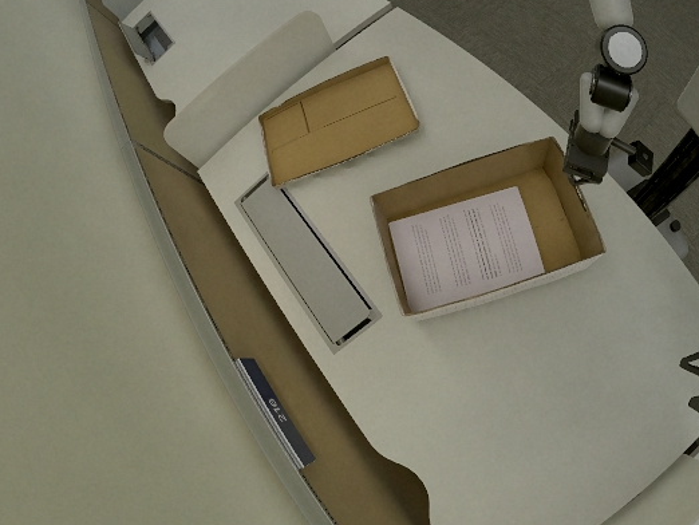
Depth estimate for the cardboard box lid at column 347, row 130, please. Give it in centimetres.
95.5

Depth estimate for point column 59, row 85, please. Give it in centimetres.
78.1

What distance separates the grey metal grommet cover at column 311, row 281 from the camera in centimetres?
90.5

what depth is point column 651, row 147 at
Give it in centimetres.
134.6

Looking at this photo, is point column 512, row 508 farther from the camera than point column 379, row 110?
No

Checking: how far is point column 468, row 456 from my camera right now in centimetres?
71.3

